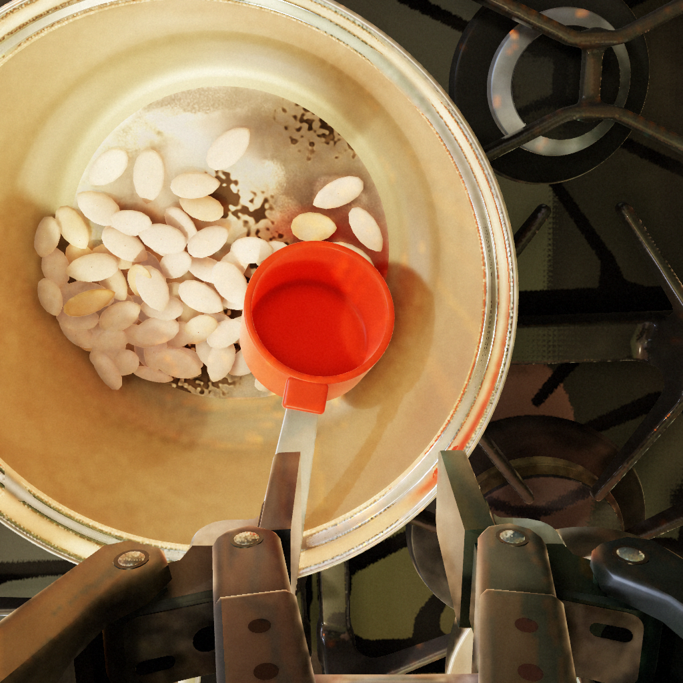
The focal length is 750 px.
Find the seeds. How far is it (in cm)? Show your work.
Location: (175, 235)
Edges: (152, 224), (217, 251)
Span in the image = √((217 - 152)² + (251 - 224)²) = 70 px
True span ≈ 2.6 cm
Distance from the camera = focal length · true span / span in the image = 750 · 2.6 / 70 = 27.9 cm
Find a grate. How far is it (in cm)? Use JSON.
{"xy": [599, 341], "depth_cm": 33.8}
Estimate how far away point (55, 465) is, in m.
0.253
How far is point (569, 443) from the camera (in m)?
0.381
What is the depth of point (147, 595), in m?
0.119
